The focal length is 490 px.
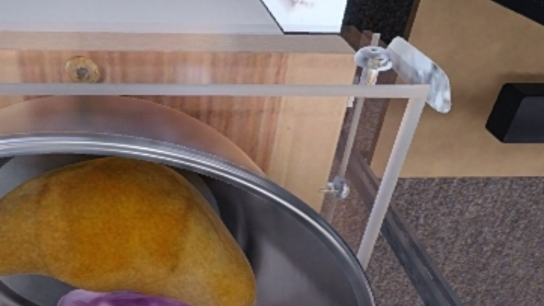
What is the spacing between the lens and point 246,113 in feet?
0.390

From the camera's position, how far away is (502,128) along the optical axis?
0.585 m

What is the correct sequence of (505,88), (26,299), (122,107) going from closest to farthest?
(122,107), (26,299), (505,88)

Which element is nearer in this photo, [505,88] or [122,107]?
[122,107]

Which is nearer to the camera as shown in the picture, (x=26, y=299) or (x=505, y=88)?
(x=26, y=299)

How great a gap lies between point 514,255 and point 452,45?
0.645m

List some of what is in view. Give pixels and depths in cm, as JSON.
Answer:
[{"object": "lumpy orange-brown toy", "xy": [139, 234], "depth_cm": 9.7}]

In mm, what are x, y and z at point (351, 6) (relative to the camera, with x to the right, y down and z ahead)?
(98, -195, 679)

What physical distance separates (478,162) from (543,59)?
0.133 metres

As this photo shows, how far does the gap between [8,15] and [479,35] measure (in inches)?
20.39

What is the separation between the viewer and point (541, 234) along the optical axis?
1.026m

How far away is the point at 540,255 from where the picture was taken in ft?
3.482

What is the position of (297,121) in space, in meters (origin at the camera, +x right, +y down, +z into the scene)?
(0.005, -0.008, 0.123)

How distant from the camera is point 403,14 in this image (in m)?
0.704

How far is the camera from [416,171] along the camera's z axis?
0.634 m

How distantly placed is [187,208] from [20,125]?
3.9cm

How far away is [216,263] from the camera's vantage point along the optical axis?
0.311 ft

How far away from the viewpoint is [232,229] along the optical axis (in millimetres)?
136
